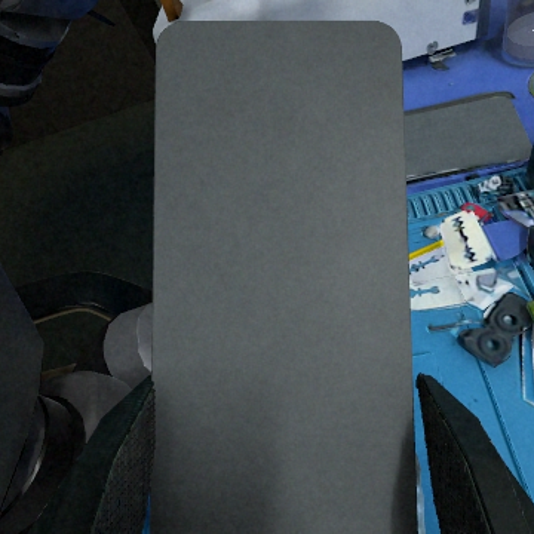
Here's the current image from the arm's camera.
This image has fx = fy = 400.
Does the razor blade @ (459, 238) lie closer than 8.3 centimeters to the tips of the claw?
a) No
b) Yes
a
